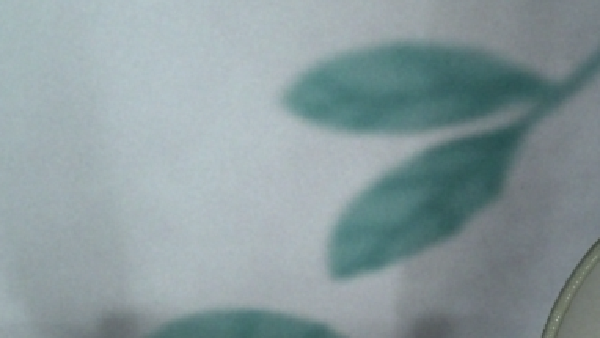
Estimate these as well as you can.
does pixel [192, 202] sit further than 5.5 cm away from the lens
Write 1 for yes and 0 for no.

1

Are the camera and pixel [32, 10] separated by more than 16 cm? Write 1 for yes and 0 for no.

0

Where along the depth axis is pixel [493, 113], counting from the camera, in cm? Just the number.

10.4

